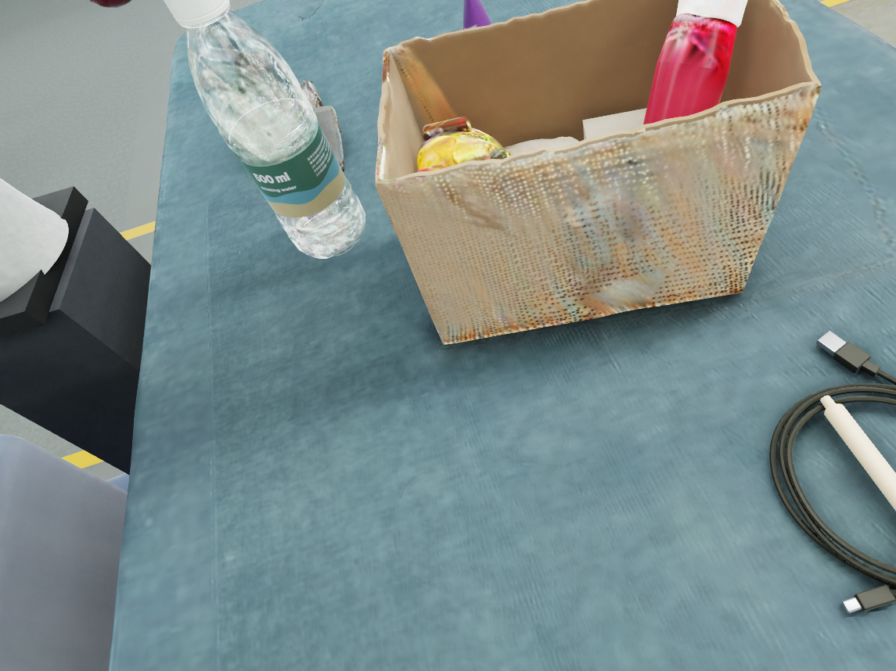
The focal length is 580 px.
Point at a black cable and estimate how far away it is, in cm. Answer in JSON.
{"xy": [875, 595], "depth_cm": 27.7}
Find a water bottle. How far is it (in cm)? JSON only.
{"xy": [318, 228], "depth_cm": 46.2}
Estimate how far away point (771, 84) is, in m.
0.334
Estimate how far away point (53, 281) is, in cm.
53.7
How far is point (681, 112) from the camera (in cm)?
34.5
